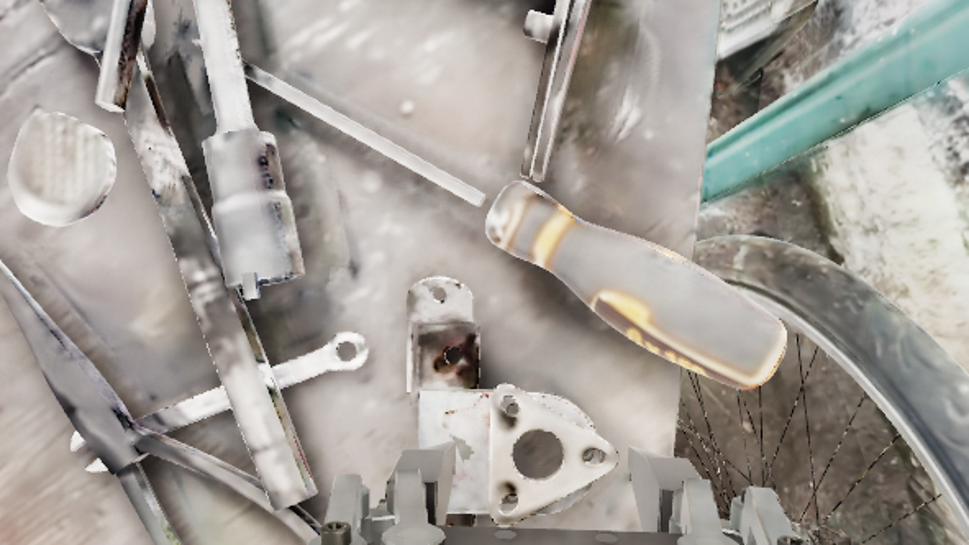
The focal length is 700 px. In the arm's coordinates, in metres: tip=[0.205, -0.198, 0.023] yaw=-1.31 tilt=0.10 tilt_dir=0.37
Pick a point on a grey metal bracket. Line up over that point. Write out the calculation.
Grey metal bracket: at (459, 412)
Spot straight below the gripper: (538, 433)
Gap right in the image: about -0.027 m
Gap up in the image: about 0.011 m
Image right, in the arm's axes = (cos(yaw), sin(yaw)) = (cos(-1.31), sin(-1.31)) = (0.258, -0.966)
Image up, in the arm's axes = (-sin(yaw), cos(yaw)) = (0.966, 0.258)
Move = gap right * image right + gap up * image up = -0.027 * (0.258, -0.966) + 0.011 * (0.966, 0.258) = (0.004, 0.029) m
Goal = tip + move = (0.205, -0.198) + (0.004, 0.029) = (0.209, -0.169) m
Distance to move = sqrt(0.004^2 + 0.029^2) = 0.029 m
Already lined up (within 0.02 m)? 0.029 >= 0.02, so no
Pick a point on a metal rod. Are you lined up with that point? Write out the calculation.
Metal rod: at (546, 119)
Spot straight below the gripper: (538, 433)
Gap right in the image: about 0.000 m
Gap up in the image: about 0.112 m
Image right, in the arm's axes = (cos(yaw), sin(yaw)) = (cos(-1.31), sin(-1.31)) = (0.258, -0.966)
Image up, in the arm's axes = (-sin(yaw), cos(yaw)) = (0.966, 0.258)
Move = gap right * image right + gap up * image up = 0.000 * (0.258, -0.966) + 0.112 * (0.966, 0.258) = (0.108, 0.029) m
Goal = tip + move = (0.205, -0.198) + (0.108, 0.029) = (0.313, -0.169) m
Distance to move = sqrt(0.108^2 + 0.029^2) = 0.112 m
Lined up (within 0.02 m)? 0.112 >= 0.02, so no
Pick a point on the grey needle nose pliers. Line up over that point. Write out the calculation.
Grey needle nose pliers: at (74, 396)
Spot straight below the gripper: (538, 433)
Gap right in the image: about -0.173 m
Gap up in the image: about 0.011 m
Image right, in the arm's axes = (cos(yaw), sin(yaw)) = (cos(-1.31), sin(-1.31)) = (0.258, -0.966)
Image up, in the arm's axes = (-sin(yaw), cos(yaw)) = (0.966, 0.258)
Move = gap right * image right + gap up * image up = -0.173 * (0.258, -0.966) + 0.011 * (0.966, 0.258) = (-0.034, 0.170) m
Goal = tip + move = (0.205, -0.198) + (-0.034, 0.170) = (0.171, -0.028) m
Distance to move = sqrt((-0.034)^2 + 0.170^2) = 0.173 m
Already lined up (within 0.02 m)? 0.173 >= 0.02, so no
